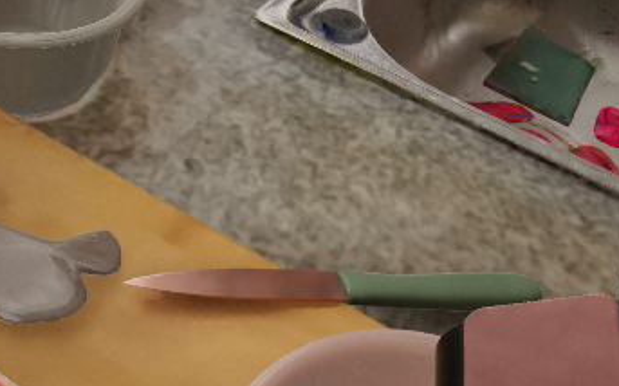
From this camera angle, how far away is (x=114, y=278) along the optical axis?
0.375 metres

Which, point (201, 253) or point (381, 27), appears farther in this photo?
point (381, 27)

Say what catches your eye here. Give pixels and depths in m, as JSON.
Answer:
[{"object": "green sponge", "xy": [547, 82], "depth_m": 0.874}, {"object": "green handled paring knife", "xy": [424, 287], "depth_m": 0.403}]

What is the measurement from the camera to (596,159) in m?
0.804

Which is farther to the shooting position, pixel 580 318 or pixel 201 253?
pixel 201 253

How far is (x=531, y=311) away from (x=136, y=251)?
0.931 ft

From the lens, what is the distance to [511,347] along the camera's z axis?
0.120 meters

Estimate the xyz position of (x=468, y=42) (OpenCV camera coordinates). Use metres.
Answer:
(0.157, -0.149, 0.908)

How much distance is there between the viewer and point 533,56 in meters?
0.895

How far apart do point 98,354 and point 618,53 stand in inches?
28.37

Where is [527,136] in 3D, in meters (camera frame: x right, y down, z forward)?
(0.129, -0.034, 0.542)

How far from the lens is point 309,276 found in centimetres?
39.5

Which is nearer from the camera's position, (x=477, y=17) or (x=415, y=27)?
(x=415, y=27)

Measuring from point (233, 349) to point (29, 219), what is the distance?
10.7cm

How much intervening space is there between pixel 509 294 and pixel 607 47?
0.577 meters

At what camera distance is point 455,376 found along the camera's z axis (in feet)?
0.410

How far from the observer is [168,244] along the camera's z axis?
39.4cm

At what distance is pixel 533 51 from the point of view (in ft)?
2.952
